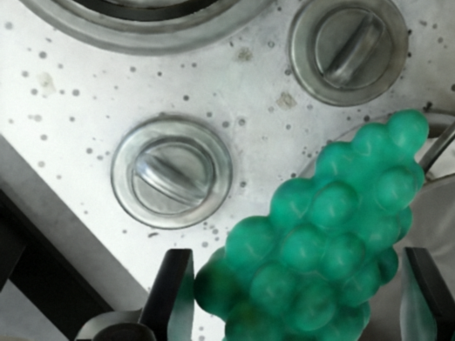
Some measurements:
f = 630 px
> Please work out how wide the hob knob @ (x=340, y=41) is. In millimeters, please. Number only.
35
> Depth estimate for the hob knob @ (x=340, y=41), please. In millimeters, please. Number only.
264
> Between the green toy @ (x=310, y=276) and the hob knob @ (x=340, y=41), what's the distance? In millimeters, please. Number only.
137
